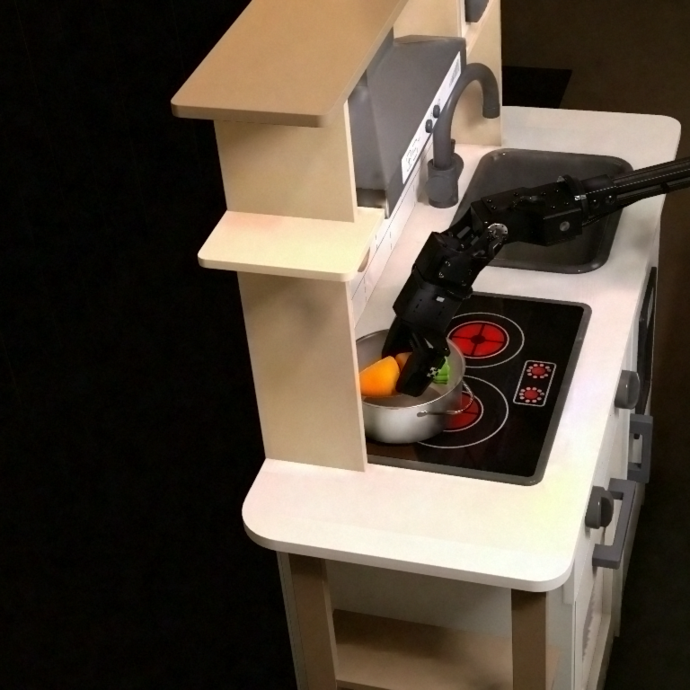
Please tell me whether the faucet at pixel (445, 183) or the toy carrot at pixel (384, 369) is farther from the camera. Answer in a sentence.
The faucet is the farther one.
Estimate the distance from the camera to pixel (80, 225). Report lengths in metres. Tell me briefly.
Roughly 2.5 m from the viewpoint.
If I drew a straight line from the faucet at pixel (445, 183) to the toy carrot at pixel (384, 369), how long would it be? Report lengths in metres. Tell me briefly.
Around 0.4 m.
How far off is pixel (632, 207) from pixel (80, 225)? Report lengths in metres. Answer in a sentence.
My estimate is 1.2 m.
camera to pixel (632, 207) distance pls
Report lengths in metres. Tell me briefly.
Approximately 1.6 m.
